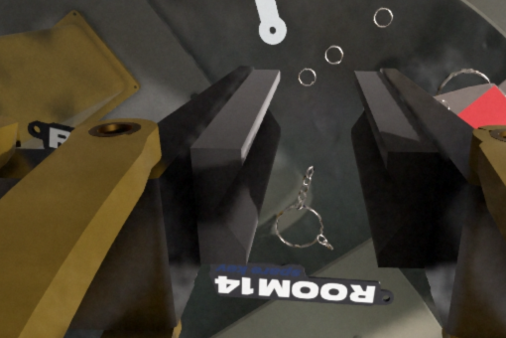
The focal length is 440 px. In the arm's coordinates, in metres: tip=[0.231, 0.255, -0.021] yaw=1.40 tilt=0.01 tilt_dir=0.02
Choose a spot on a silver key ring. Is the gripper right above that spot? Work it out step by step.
Silver key ring: at (321, 227)
Where the gripper would land: (317, 64)
Gap right in the picture ≈ 0.004 m
Gap up in the picture ≈ -0.082 m
Picture right, in the arm's axes = (cos(yaw), sin(yaw)) = (cos(1.40), sin(1.40)) = (0.170, 0.985)
Picture up, in the arm's axes = (-sin(yaw), cos(yaw)) = (-0.985, 0.170)
Move = gap right · picture right + gap up · picture up = 0.004 · (0.170, 0.985) + (-0.082) · (-0.985, 0.170) = (0.081, -0.010) m
Target = tip + move = (0.231, 0.255) + (0.081, -0.010) = (0.312, 0.245) m
Length of the move = √(0.081² + (-0.010)²) = 0.082 m
Lined up (within 0.02 m)? 0.082 ≥ 0.02, so no
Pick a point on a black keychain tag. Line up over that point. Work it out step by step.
Black keychain tag: at (295, 278)
Where the gripper would land: (317, 64)
Gap right in the picture ≈ -0.010 m
Gap up in the picture ≈ -0.113 m
Picture right, in the arm's axes = (cos(yaw), sin(yaw)) = (cos(1.40), sin(1.40)) = (0.170, 0.985)
Picture up, in the arm's axes = (-sin(yaw), cos(yaw)) = (-0.985, 0.170)
Move = gap right · picture right + gap up · picture up = -0.010 · (0.170, 0.985) + (-0.113) · (-0.985, 0.170) = (0.110, -0.029) m
Target = tip + move = (0.231, 0.255) + (0.110, -0.029) = (0.341, 0.226) m
Length of the move = √(0.110² + (-0.029)²) = 0.114 m
Lined up to begin with (within 0.02 m)? 0.114 ≥ 0.02, so no
